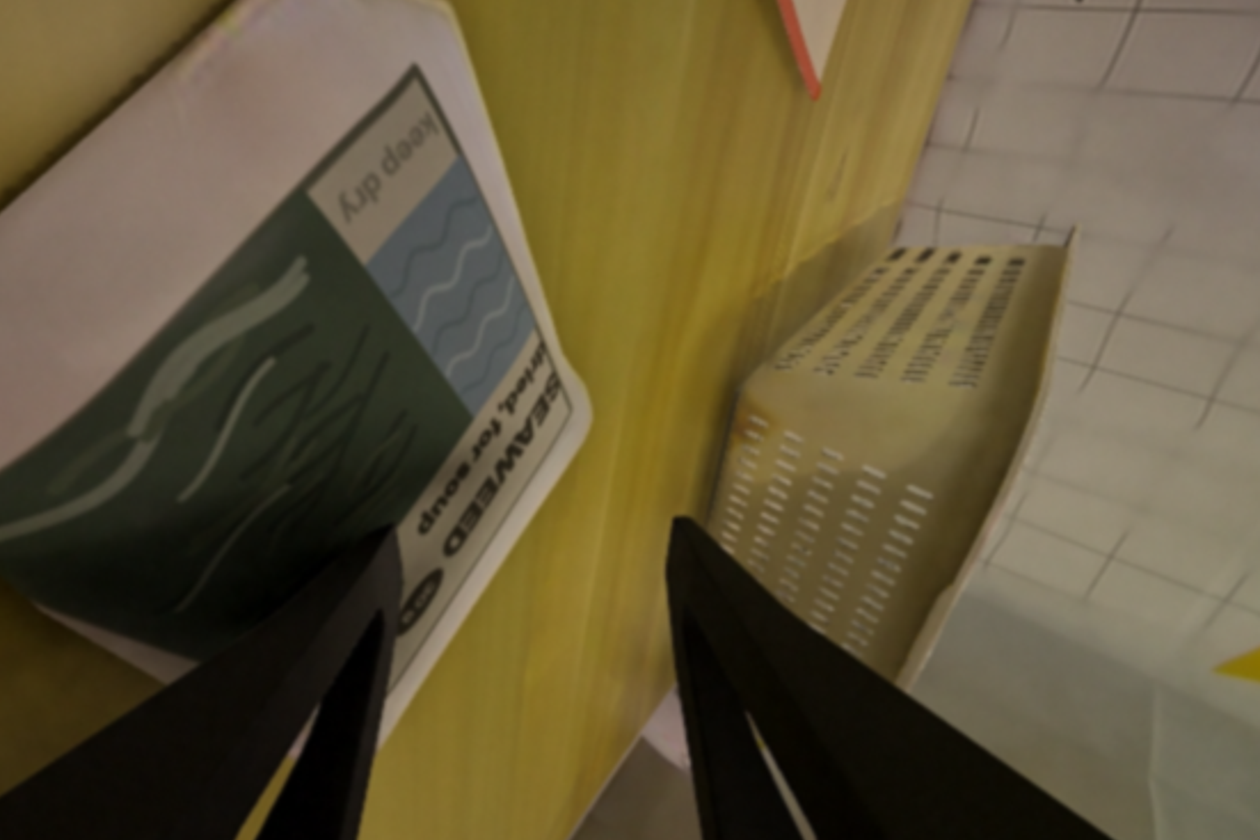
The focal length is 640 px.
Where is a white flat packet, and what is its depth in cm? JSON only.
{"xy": [131, 481], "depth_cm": 7.2}
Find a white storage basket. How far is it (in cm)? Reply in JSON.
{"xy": [810, 397], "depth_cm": 26.1}
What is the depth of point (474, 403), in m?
0.118
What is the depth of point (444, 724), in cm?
17.9
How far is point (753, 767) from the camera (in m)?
0.091
